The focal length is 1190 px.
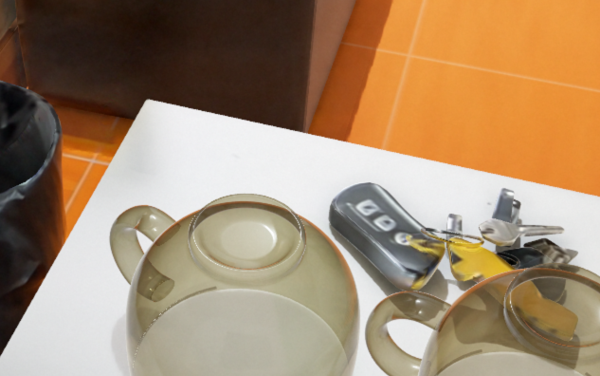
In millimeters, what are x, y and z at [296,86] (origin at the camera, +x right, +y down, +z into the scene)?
(-5, -140, 1652)

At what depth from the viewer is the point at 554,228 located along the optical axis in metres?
0.587

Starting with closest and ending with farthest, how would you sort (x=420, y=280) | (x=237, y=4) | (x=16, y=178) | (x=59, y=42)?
(x=420, y=280), (x=16, y=178), (x=237, y=4), (x=59, y=42)

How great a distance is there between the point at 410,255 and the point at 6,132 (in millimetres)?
959

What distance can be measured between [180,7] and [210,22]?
4.5 cm

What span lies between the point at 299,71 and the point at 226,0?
0.143 m

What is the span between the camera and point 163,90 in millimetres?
1709

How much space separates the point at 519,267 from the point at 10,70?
1.285m

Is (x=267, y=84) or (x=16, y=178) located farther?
(x=267, y=84)

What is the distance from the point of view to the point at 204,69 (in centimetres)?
166.5

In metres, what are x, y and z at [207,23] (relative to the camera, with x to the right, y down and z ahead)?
(-0.125, -0.222, 1.607)

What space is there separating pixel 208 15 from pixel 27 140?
32.0 centimetres

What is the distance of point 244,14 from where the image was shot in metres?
1.583

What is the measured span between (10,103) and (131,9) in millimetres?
282

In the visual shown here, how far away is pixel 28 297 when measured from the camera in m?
1.348

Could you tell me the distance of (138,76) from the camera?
169.9cm

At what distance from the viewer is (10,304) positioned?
1.330 metres

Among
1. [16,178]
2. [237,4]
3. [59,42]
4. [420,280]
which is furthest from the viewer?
[59,42]

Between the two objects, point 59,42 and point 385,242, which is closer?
point 385,242

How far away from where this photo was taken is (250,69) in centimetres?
164.7

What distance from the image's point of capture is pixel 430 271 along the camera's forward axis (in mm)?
558

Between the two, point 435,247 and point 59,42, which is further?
point 59,42

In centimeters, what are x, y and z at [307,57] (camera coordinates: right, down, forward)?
(1.0, -17.7, 162.3)
